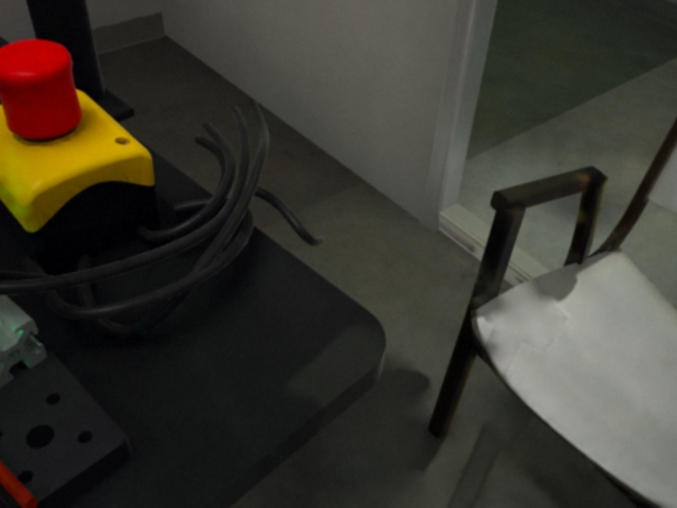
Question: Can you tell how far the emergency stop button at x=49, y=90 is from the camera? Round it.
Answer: About 35 cm.

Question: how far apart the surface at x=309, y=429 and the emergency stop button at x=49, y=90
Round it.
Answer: About 20 cm.

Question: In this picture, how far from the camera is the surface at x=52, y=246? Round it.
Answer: About 37 cm.

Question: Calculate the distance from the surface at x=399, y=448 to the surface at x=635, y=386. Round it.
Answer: About 50 cm.

